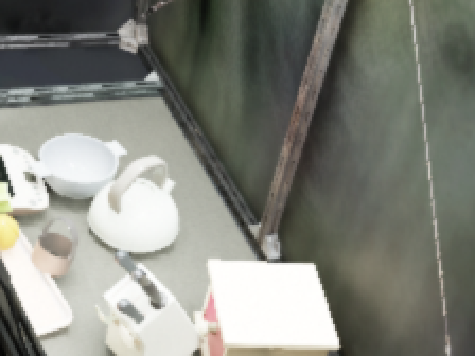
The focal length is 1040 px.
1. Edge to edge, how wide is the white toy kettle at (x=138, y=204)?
It measures about 0.4 feet.
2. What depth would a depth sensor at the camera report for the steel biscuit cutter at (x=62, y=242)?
Somewhere near 4.9 feet.
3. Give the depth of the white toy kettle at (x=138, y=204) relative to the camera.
5.0 feet.
